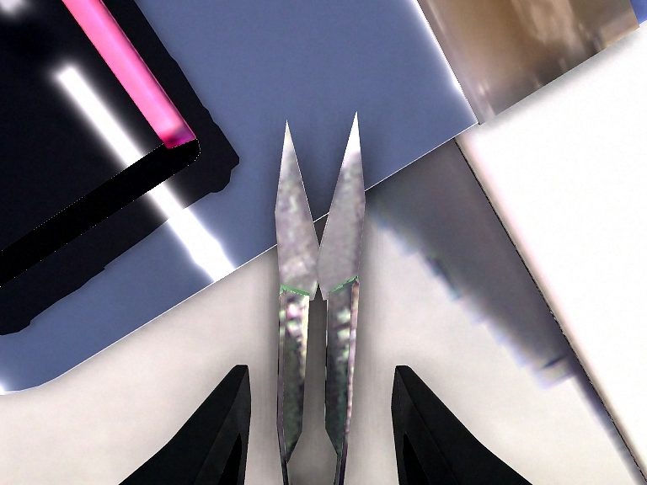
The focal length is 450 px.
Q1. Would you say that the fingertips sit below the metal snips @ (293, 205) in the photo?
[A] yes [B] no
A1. [A]

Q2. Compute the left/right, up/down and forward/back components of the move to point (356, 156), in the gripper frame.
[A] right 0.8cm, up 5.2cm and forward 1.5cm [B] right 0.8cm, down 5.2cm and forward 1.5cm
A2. [A]

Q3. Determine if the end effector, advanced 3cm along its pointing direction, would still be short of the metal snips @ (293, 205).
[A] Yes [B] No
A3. [B]

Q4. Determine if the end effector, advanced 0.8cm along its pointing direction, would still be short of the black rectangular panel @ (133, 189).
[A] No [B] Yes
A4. [B]

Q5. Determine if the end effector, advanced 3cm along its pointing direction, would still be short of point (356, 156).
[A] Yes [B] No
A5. [B]

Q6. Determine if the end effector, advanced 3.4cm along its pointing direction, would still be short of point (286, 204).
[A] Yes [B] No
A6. [B]

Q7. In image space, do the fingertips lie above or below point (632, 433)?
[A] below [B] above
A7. [B]

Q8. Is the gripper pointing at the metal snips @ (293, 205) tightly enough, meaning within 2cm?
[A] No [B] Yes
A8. [A]

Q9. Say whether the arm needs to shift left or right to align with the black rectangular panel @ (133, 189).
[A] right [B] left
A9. [B]

